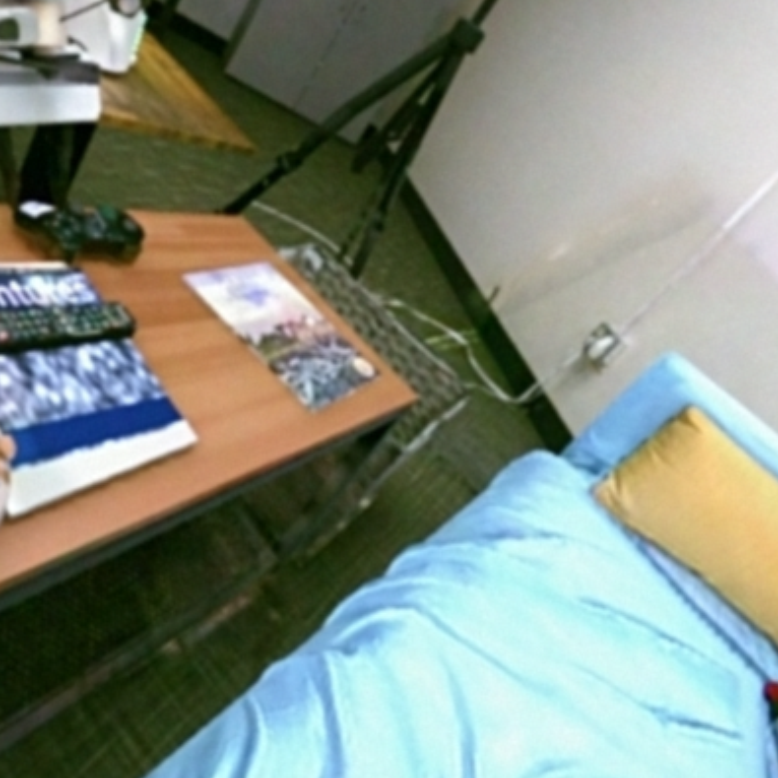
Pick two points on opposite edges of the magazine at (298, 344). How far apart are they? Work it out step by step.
True size ~ 25.7 cm
Edges: (223, 269), (347, 393)
Apparent size = sqrt((347 - 223)**2 + (393 - 269)**2) = 175 px
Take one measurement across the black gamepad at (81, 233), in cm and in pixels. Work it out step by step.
True size ~ 14.1 cm
Edges: (25, 231), (145, 236)
Apparent size = sqrt((145 - 25)**2 + (236 - 231)**2) = 120 px
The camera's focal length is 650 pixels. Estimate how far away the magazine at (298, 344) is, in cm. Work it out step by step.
Distance from the camera = focal length * true size / apparent size = 650 * 25.7 / 175 = 95.5 cm
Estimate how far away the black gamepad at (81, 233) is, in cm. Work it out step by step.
Distance from the camera = focal length * true size / apparent size = 650 * 14.1 / 120 = 76.4 cm
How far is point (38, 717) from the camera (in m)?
0.767
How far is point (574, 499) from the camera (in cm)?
107.1
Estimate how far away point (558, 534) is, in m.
0.944
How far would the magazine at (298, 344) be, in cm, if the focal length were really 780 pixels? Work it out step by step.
Distance from the camera = focal length * true size / apparent size = 780 * 25.7 / 175 = 114.5 cm
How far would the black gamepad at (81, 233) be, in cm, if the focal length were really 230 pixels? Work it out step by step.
Distance from the camera = focal length * true size / apparent size = 230 * 14.1 / 120 = 27.0 cm
